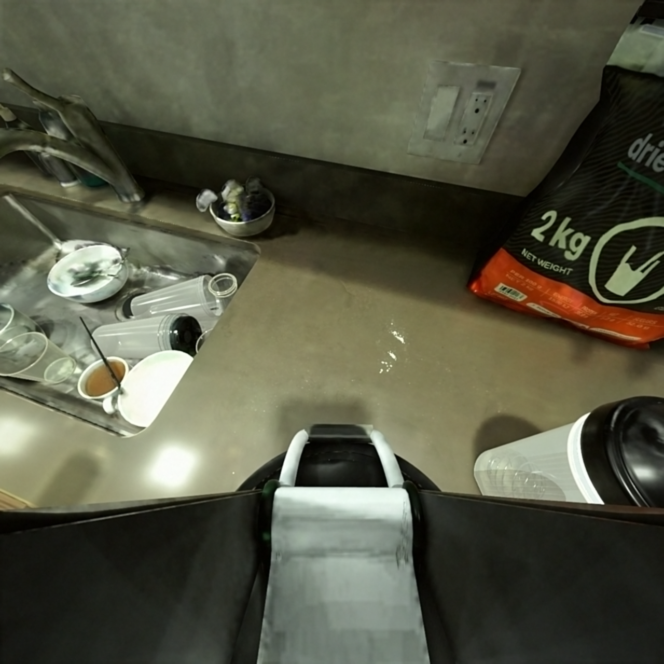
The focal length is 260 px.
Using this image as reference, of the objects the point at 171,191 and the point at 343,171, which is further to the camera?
the point at 171,191

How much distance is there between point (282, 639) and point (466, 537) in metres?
0.043

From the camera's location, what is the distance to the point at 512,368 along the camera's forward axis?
15.82 inches

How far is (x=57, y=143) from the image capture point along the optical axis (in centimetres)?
45.5

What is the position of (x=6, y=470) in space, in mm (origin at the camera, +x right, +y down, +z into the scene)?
(-405, 173, 327)

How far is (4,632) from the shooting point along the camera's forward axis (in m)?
0.017

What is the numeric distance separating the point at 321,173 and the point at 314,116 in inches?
3.40

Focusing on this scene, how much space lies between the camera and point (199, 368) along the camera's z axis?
0.398 m

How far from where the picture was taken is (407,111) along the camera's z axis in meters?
0.407

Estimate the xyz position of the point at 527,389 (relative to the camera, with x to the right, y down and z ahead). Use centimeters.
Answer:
(28.6, 8.5, 38.5)

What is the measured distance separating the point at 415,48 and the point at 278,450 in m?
0.561

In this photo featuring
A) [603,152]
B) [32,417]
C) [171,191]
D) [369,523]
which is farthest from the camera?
[171,191]

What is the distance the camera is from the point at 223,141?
0.540 metres

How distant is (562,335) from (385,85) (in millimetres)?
480

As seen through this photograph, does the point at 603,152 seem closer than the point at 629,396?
Yes

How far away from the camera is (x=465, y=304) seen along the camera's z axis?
46.3 centimetres

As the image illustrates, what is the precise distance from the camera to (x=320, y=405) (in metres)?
0.371
